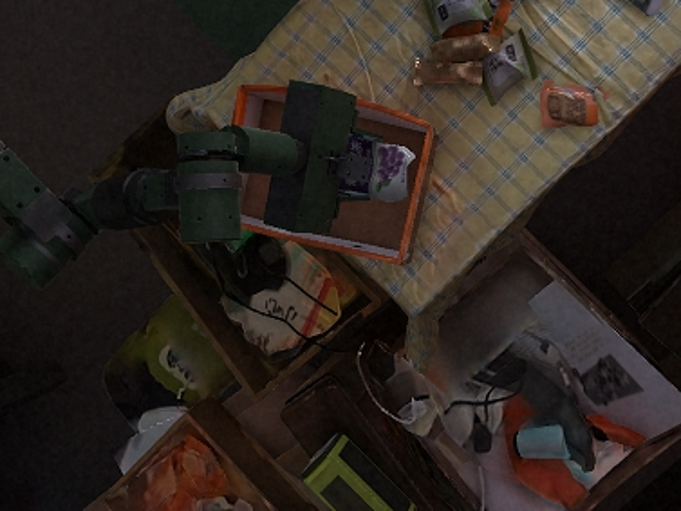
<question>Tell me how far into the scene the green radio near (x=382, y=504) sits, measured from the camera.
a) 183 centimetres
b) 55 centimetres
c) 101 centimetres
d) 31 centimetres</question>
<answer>c)</answer>
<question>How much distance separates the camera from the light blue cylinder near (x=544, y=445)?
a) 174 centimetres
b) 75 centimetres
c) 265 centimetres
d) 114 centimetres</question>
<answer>d)</answer>
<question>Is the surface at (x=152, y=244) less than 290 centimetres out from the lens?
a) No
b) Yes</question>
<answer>b)</answer>
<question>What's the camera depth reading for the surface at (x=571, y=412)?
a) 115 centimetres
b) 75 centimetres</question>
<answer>a)</answer>
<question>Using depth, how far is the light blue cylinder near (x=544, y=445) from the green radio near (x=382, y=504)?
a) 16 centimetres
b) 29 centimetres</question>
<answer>b)</answer>
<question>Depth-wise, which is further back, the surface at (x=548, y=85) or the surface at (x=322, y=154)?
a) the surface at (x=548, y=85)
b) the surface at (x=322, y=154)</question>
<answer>a)</answer>
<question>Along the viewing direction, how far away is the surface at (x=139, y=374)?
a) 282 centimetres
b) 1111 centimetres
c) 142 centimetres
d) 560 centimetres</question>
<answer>c)</answer>
